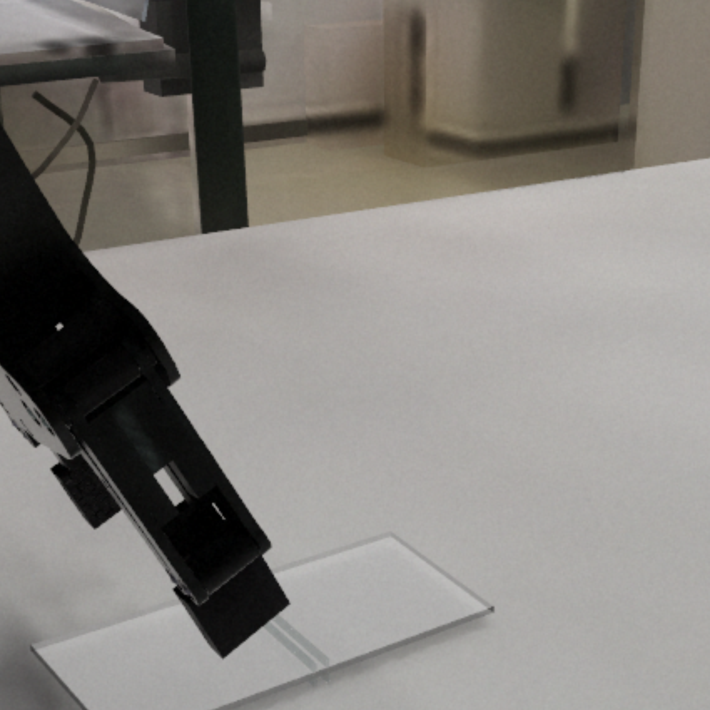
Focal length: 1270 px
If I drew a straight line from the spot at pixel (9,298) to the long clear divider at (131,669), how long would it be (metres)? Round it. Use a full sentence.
As the crow flies, the spot at pixel (9,298) to the long clear divider at (131,669) is 0.11 metres.
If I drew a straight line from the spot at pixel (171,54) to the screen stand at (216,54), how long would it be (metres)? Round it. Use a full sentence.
As the crow flies, the spot at pixel (171,54) to the screen stand at (216,54) is 0.09 metres.
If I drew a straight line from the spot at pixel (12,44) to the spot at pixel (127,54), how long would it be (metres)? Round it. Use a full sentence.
As the crow flies, the spot at pixel (12,44) to the spot at pixel (127,54) is 0.07 metres.
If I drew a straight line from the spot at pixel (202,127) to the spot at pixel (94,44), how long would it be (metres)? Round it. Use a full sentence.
As the crow flies, the spot at pixel (202,127) to the spot at pixel (94,44) is 0.14 metres.
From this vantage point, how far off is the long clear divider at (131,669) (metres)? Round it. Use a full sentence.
In camera coordinates, the long clear divider at (131,669) has a depth of 0.30 metres.
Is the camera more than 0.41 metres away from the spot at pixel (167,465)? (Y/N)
N.
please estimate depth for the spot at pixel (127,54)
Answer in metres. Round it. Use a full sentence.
Seen from the camera, the spot at pixel (127,54) lies at a depth of 0.72 metres.
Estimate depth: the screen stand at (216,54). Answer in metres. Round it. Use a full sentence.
The camera is separated from the screen stand at (216,54) by 0.83 metres.
